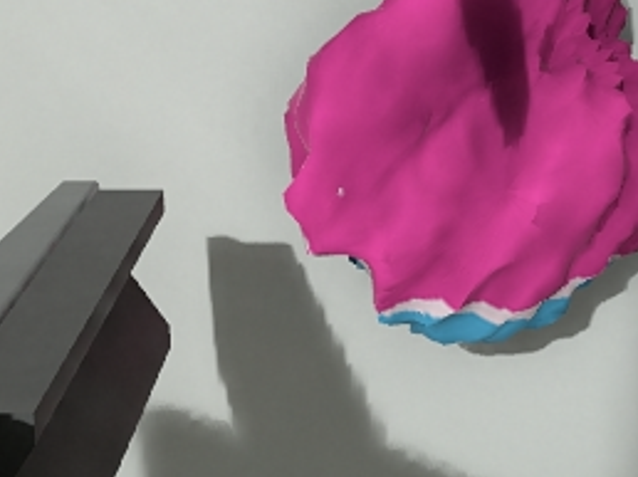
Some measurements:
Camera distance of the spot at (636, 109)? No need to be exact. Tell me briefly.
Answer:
About 20 cm from the camera.
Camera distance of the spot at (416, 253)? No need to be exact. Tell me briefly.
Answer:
About 20 cm from the camera.
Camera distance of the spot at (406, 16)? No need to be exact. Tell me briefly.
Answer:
About 20 cm from the camera.
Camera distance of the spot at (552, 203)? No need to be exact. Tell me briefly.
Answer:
About 20 cm from the camera.
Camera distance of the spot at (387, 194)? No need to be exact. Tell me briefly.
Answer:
About 20 cm from the camera.
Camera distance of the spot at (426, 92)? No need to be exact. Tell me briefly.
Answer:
About 20 cm from the camera.
